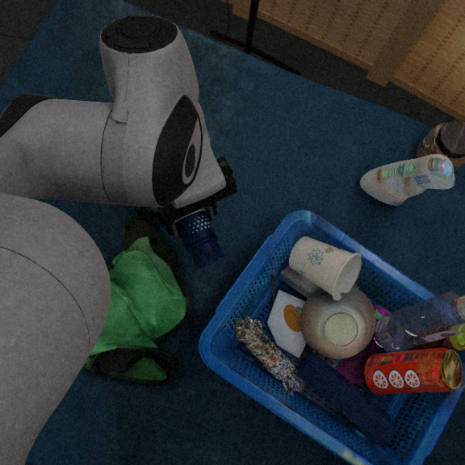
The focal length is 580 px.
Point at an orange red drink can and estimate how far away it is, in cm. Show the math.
Location: (415, 375)
Endpoints: (364, 372), (462, 369)
Apparent size = √((462 − 364)² + (372 − 369)²) = 98 px
True size ≈ 14.5 cm
Depth = focal length × true size / apparent size = 580 × 14.5 / 98 = 85.8 cm
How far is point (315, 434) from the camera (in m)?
0.787
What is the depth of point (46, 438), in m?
0.825
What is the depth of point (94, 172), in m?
0.517
